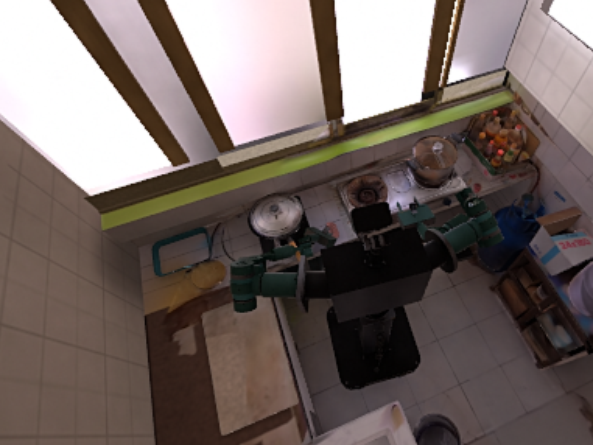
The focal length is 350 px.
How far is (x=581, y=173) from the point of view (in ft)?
5.12

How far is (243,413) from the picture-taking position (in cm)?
158.6

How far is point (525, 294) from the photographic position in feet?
6.25

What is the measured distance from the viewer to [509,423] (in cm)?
186.3

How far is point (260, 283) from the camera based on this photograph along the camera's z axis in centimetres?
115.0

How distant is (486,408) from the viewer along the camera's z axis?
193.3 cm

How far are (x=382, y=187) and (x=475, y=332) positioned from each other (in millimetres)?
1215

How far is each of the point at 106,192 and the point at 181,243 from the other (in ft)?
1.55

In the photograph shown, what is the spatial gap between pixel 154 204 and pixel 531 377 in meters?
2.45

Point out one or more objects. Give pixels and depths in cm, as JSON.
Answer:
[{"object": "beige cutting board", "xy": [246, 366], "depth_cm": 169.0}]

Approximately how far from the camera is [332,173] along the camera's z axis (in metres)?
2.03

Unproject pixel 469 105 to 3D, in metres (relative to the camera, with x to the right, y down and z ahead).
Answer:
(1.040, -0.711, 1.948)

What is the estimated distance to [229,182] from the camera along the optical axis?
6.354ft

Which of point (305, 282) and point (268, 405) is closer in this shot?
point (305, 282)

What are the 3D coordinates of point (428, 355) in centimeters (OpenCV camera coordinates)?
(88.3, 88.9, 216.6)

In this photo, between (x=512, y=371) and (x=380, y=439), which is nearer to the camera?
(x=380, y=439)

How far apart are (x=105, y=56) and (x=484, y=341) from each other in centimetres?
248.5

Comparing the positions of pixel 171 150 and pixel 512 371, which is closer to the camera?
pixel 171 150
